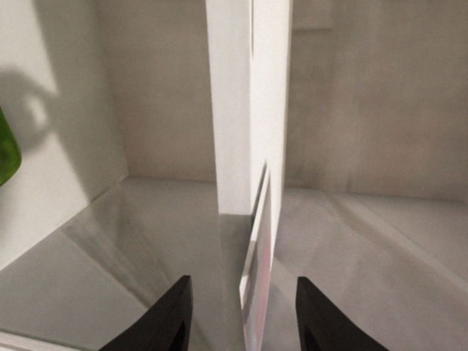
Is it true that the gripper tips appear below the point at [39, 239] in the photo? Yes.
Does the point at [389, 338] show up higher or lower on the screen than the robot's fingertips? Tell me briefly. The point at [389, 338] is lower in the 2D image.
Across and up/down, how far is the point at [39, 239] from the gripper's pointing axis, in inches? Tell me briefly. Move 9 inches to the left and 4 inches down.
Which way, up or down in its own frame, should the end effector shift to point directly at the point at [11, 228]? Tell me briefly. It's down in the gripper's frame.
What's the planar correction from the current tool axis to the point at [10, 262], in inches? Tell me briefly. Go 9 inches to the left and 4 inches down.
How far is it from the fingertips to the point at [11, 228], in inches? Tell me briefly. Roughly 11 inches.
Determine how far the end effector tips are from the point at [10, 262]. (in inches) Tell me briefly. approx 11 inches
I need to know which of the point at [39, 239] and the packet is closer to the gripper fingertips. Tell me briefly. Nearer: the packet
